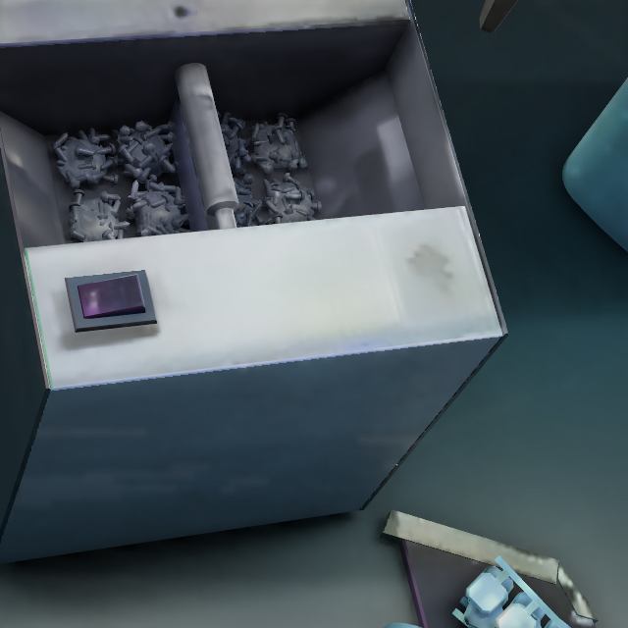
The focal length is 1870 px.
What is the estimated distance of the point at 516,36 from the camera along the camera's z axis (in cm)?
71.5

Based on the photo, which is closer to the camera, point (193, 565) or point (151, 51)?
point (151, 51)

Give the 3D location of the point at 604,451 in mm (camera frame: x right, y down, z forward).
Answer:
(101, 48, 647)

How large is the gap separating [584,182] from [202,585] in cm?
20.8

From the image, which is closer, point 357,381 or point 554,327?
point 357,381

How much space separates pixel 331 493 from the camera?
1.911ft

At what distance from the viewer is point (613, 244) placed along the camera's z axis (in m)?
0.69

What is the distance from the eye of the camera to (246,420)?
502mm

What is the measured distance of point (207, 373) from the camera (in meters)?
0.46

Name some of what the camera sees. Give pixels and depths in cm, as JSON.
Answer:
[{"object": "button strip", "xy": [491, 593], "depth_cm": 58.9}]

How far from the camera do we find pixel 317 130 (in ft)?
1.82

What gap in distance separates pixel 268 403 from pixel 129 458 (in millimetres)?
44

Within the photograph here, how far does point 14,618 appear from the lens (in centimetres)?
57.0

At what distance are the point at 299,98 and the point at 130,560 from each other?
15.5cm

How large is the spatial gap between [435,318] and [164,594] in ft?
0.51

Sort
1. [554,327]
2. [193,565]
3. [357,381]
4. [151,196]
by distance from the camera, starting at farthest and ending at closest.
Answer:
1. [554,327]
2. [193,565]
3. [151,196]
4. [357,381]

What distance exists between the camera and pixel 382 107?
54.3cm

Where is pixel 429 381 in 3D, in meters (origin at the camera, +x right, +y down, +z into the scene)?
(0.031, 0.018, 0.507)
